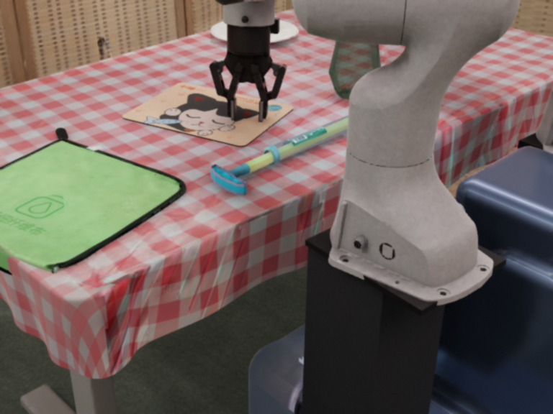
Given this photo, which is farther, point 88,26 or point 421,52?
point 88,26

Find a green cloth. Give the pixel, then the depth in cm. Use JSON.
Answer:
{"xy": [37, 226], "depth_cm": 106.7}

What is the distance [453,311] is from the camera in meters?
1.22

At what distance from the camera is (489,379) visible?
1215 millimetres

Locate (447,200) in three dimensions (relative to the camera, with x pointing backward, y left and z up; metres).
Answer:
(-0.968, -0.214, 0.009)

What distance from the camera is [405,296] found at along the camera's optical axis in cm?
93.6

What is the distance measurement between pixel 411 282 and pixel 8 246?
1.732 feet

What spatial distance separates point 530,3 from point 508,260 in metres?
1.28

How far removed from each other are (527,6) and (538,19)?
49 mm

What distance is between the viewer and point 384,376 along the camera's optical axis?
106.6 centimetres

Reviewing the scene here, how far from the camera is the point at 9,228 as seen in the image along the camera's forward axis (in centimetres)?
106.3

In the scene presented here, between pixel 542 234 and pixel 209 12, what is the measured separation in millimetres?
1424

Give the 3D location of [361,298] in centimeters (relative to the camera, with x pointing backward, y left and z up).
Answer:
(-101.7, -11.1, -12.1)

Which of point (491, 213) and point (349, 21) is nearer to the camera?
point (349, 21)

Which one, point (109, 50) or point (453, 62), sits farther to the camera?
point (109, 50)

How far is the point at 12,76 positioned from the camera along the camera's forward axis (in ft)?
6.05

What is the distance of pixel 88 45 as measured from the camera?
1.97m

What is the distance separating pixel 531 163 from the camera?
3.934ft
